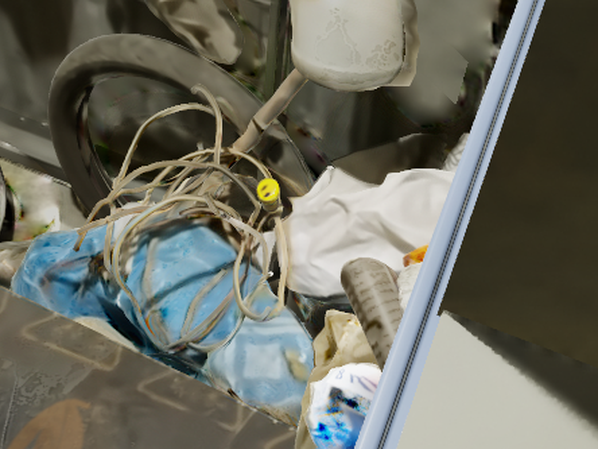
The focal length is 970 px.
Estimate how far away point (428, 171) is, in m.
1.35
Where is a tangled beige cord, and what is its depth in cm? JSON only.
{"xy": [267, 189], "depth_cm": 132.9}
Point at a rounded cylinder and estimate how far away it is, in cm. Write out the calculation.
Location: (381, 308)
Opposite edges: (358, 319), (398, 301)
Span in pixels = √((398 − 358)² + (319 − 301)²) = 44 px
Actual span ≈ 2.0 cm
Distance from the camera = focal length × actual span ÷ span in pixels = 970 × 2.0 ÷ 44 = 44.1 cm
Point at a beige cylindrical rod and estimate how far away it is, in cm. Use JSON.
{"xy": [271, 107], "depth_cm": 141.2}
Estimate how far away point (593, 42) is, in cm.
15.5
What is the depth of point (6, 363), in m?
0.86
